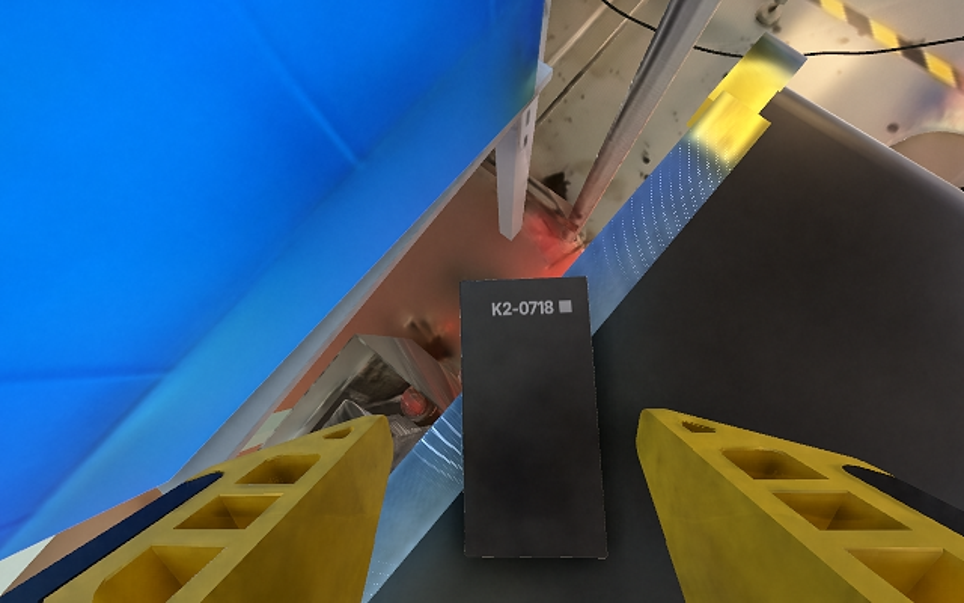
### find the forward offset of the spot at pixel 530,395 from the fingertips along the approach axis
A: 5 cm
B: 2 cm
B

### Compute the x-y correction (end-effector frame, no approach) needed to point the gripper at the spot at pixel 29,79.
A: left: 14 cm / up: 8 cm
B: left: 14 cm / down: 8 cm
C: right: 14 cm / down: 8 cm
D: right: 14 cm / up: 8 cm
A

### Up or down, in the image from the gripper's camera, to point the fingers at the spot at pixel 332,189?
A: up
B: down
A

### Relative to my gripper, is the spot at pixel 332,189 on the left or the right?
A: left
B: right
A

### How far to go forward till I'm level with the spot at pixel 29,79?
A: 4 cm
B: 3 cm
A

